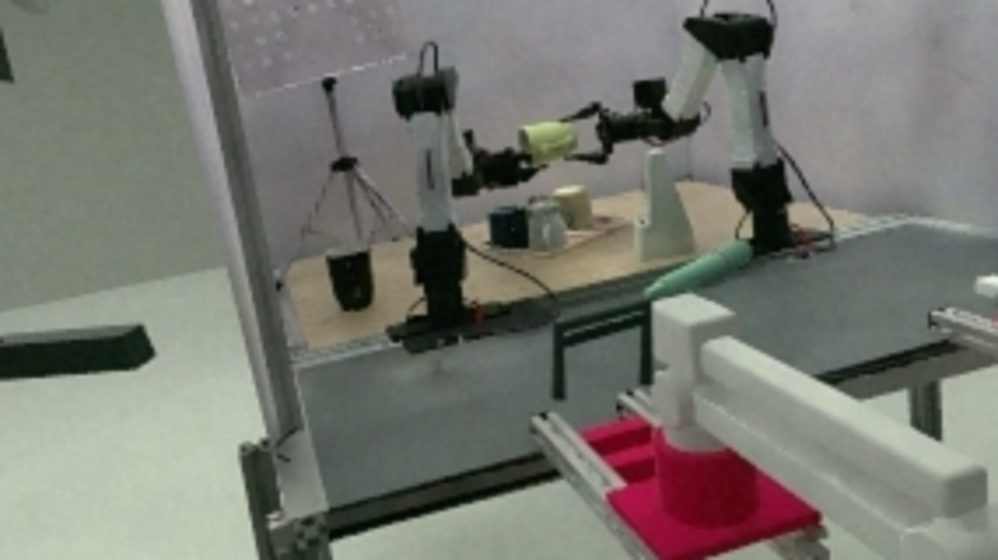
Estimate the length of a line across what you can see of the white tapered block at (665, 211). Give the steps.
Physical size ≈ 18.0 cm
Opposite edges: (665, 161), (665, 259)
Size in pixels = 259 − 161 = 98 px
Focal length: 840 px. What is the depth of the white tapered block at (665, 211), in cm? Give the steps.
Distance = focal length × physical size ÷ size in pixels = 840 × 18.0 ÷ 98 = 154.3 cm
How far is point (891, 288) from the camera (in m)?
1.21
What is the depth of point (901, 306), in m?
1.14
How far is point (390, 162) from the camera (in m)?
2.12
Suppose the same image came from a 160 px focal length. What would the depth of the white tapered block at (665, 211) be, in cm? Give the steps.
Distance = focal length × physical size ÷ size in pixels = 160 × 18.0 ÷ 98 = 29.4 cm
